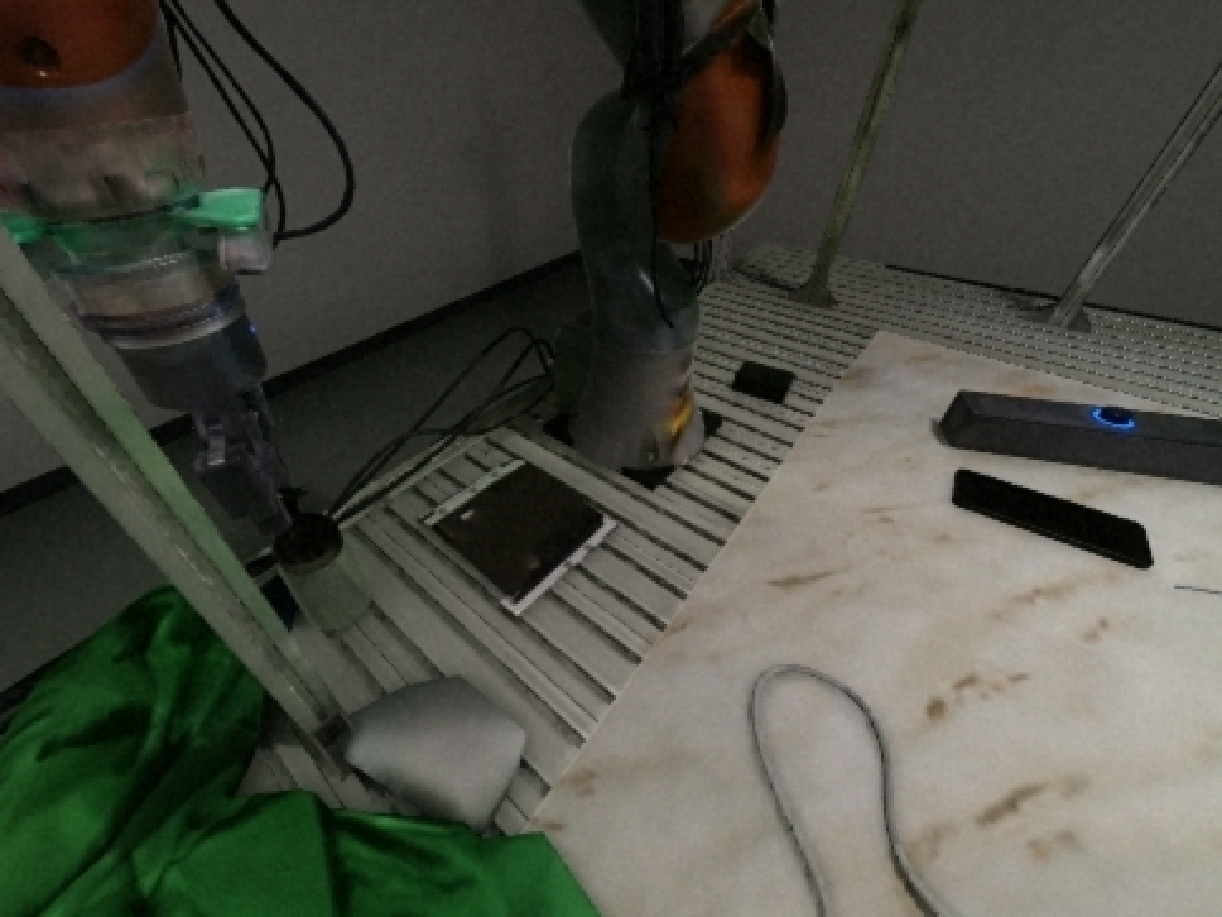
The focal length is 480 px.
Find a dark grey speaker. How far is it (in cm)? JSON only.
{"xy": [1198, 438], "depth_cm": 57.3}
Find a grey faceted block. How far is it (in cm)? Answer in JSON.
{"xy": [470, 769], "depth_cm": 37.3}
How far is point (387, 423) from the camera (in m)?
2.025
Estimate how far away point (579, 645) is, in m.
0.470
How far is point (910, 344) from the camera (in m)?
0.883
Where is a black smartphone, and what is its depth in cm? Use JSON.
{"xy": [1041, 521], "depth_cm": 54.8}
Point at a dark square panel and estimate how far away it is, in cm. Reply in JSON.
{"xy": [531, 516], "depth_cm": 58.3}
